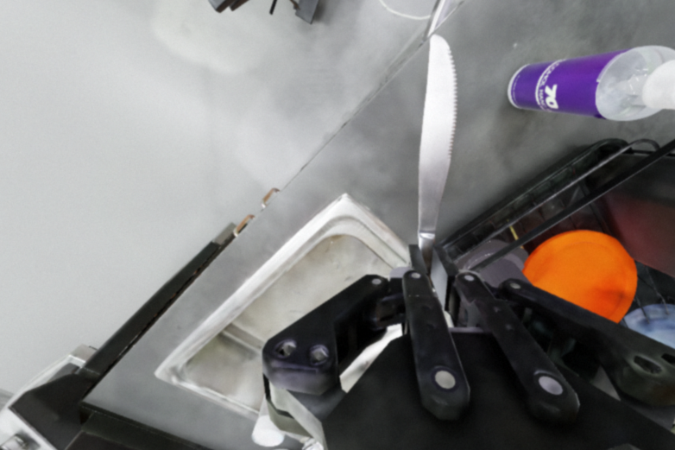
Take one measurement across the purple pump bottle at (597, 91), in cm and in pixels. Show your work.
Physical span ≈ 5.4 cm
Edges: (592, 54), (602, 119)
Span in the image = √((602 - 592)² + (119 - 54)²) = 66 px
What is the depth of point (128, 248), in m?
1.380
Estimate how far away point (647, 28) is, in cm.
28.4
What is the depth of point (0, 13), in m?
0.932
